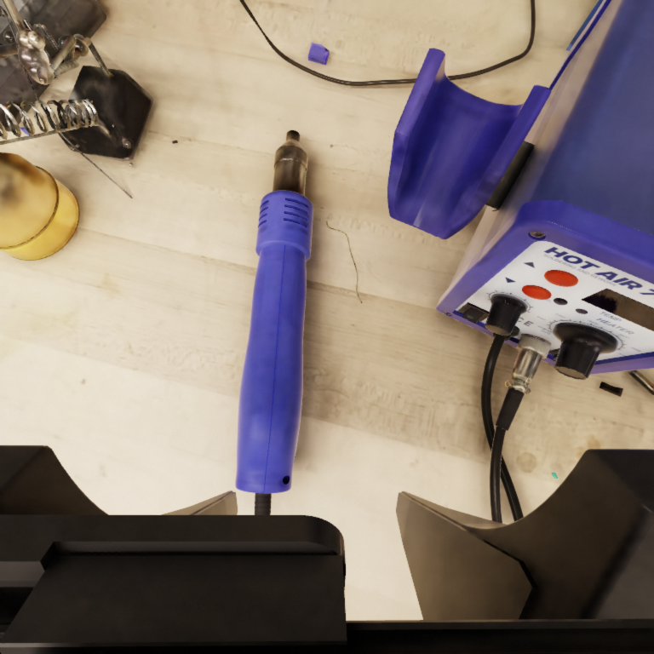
The along-axis distance from the fingertips to the metal cable connector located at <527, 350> works out to 0.080 metres.
From the hand camera's perspective, the metal cable connector is offset from the gripper centerline by 0.025 metres up.
In the wrist camera image, pointing straight at the thin black wire located at <243, 2> requires the gripper to move up.
Measured along the approach axis, the fingertips are short of the thin black wire located at <243, 2> by 0.296 metres.
Lining my fingers up with the soldering iron spring stand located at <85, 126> takes a sideways move of 0.156 metres left.
To bring the fingertips to the black cable located at <490, 371>, the gripper must move 0.104 metres right, 0.010 metres up and 0.081 metres forward.
